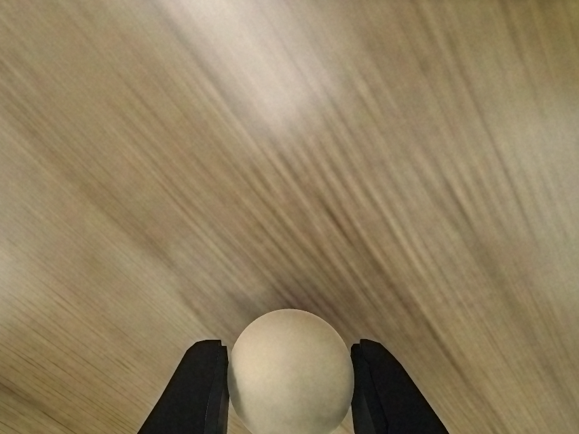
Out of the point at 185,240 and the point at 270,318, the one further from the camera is the point at 185,240.
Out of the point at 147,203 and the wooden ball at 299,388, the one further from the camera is the point at 147,203.
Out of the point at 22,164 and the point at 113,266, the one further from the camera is the point at 113,266.
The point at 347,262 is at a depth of 14cm.
